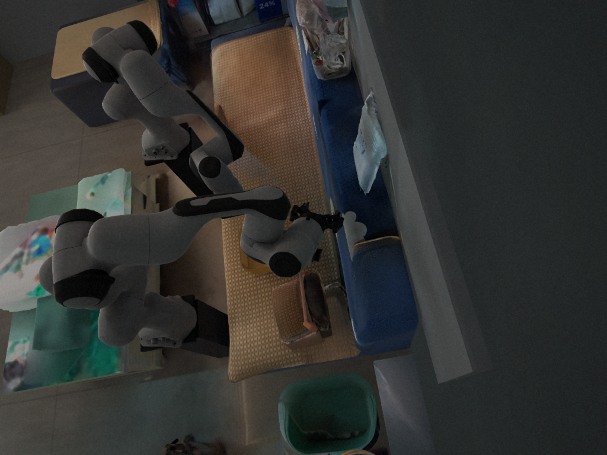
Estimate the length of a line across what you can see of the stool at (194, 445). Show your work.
Real size ≈ 25.0 cm
Opposite edges: (165, 445), (223, 445)
Apparent size = 223 - 165 = 58 px
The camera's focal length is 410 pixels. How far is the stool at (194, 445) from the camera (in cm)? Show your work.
Depth = focal length * real size / apparent size = 410 * 25.0 / 58 = 176.7 cm
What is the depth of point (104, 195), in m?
1.868
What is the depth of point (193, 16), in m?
2.527
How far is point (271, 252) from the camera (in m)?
0.908
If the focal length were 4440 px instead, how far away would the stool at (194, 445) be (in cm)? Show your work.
Depth = focal length * real size / apparent size = 4440 * 25.0 / 58 = 1913.8 cm
